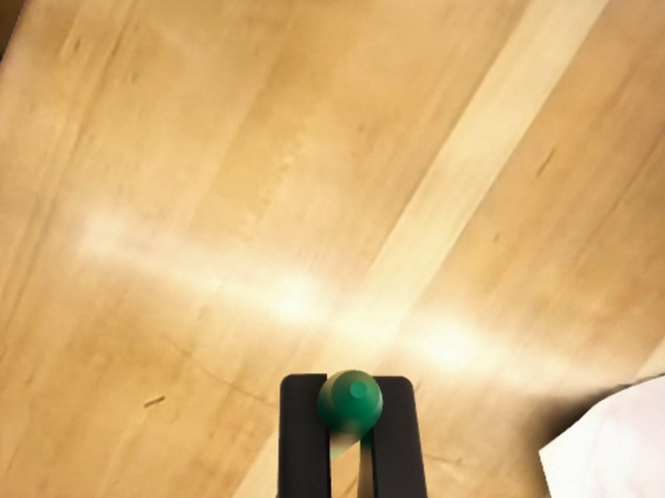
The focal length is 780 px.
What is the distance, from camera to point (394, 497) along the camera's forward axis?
9.8 cm

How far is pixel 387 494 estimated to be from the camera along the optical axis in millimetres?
98

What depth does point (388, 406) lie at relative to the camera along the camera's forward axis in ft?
0.356

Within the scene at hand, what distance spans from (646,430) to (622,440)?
0.45 inches

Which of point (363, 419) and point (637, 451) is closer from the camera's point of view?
point (363, 419)

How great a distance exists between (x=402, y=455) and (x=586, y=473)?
0.300 meters

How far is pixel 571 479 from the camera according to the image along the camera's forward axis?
0.364 metres

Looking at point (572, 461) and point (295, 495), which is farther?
point (572, 461)

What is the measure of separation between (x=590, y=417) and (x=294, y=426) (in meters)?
0.288

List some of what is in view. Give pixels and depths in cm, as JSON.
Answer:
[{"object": "green pen", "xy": [344, 404], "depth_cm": 9.4}]

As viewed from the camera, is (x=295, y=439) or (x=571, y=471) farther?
(x=571, y=471)

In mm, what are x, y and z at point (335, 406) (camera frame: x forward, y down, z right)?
(96, 19, 0)

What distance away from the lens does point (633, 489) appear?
1.243 feet

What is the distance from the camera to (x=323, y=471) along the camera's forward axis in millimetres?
100

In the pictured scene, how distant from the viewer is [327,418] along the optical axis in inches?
4.04

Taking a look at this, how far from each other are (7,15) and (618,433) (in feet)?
1.753

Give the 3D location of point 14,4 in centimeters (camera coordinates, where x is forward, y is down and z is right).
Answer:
(60.9, -19.4, -25.2)

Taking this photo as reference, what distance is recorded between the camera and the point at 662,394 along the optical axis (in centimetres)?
36.3
